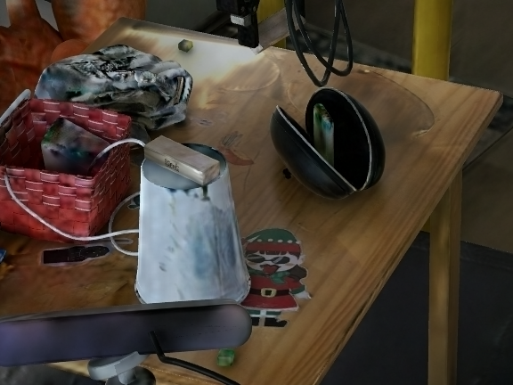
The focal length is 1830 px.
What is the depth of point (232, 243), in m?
1.755
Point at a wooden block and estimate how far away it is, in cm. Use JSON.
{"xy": [158, 148], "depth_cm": 173.0}
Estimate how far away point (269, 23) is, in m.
1.858
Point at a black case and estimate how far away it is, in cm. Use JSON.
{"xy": [299, 153], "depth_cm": 191.8}
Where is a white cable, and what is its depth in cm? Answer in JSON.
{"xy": [42, 220], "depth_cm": 181.8}
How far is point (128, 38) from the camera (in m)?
2.231
